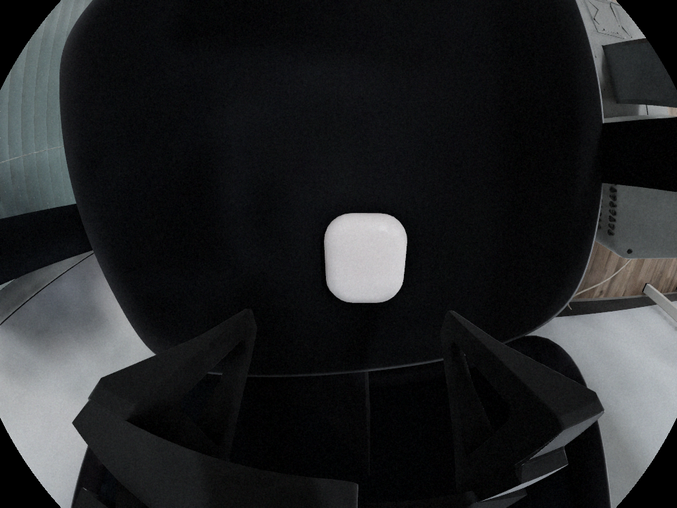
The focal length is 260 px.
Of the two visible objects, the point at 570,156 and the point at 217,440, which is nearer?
the point at 217,440

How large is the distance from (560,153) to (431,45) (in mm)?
121

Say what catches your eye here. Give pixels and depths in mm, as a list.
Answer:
- small white case (361, 274): 160 mm

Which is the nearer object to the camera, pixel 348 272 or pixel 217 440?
pixel 217 440

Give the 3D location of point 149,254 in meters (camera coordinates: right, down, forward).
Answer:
(-0.169, 0.000, 0.188)

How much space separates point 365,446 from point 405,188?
231mm

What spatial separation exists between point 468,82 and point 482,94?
0.041 ft

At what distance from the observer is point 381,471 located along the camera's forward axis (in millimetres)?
177

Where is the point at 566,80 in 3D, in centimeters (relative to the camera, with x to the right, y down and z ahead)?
(17.1, -13.0, 10.7)

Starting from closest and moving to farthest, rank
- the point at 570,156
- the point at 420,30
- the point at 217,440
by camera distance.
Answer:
the point at 217,440 → the point at 420,30 → the point at 570,156

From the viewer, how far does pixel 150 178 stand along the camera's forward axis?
6.29 inches

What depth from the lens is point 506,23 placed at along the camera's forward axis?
0.324 ft

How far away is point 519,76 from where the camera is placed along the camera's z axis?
0.377ft

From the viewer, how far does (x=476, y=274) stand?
17.7 cm

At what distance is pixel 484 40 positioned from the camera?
10.8cm

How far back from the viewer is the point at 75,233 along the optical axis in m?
0.179

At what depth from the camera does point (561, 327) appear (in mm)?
569

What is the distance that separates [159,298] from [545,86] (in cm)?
37.1
